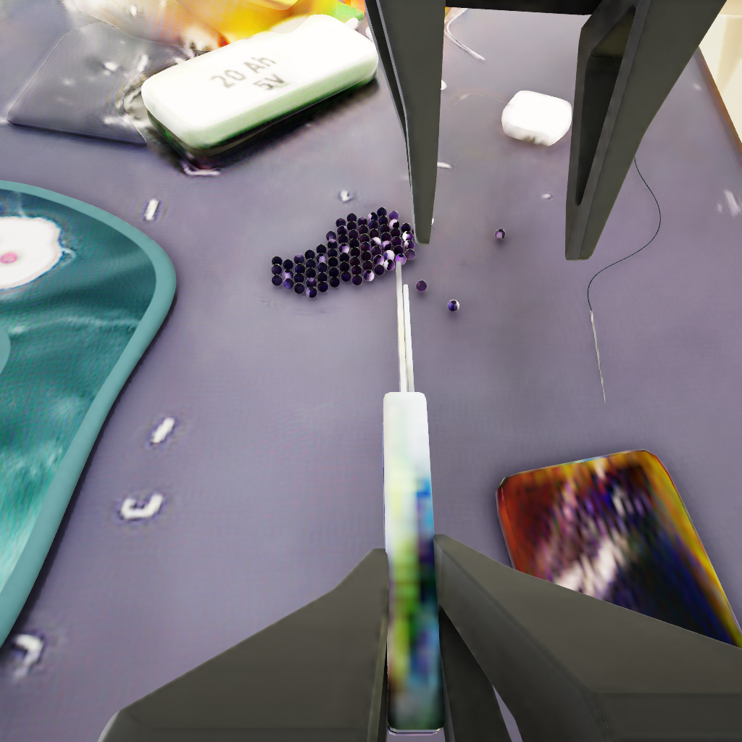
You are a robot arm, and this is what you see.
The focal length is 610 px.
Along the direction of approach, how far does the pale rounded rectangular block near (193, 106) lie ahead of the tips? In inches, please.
11.6
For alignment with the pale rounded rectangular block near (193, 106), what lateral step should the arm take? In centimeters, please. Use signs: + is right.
-11.5
